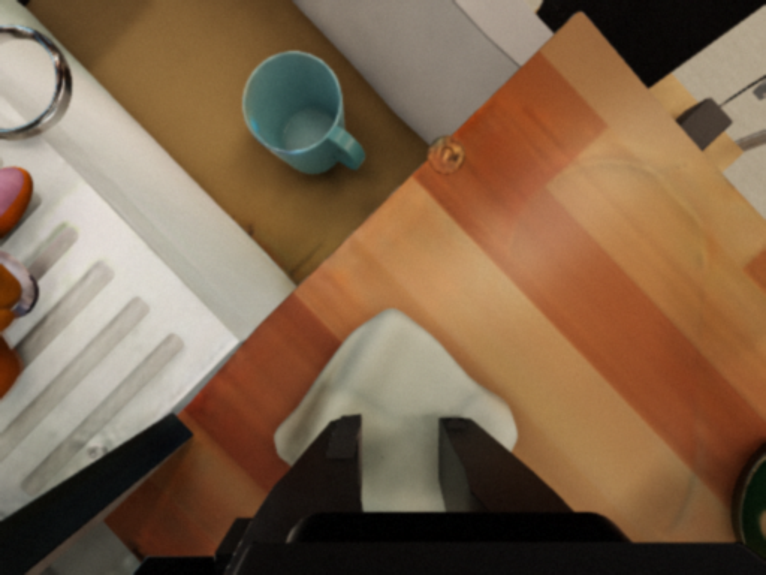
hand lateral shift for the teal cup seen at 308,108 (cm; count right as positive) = -6.1
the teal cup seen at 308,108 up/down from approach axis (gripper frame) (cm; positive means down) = -18.1
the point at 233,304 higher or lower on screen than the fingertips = higher
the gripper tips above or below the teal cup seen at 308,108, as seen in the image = below
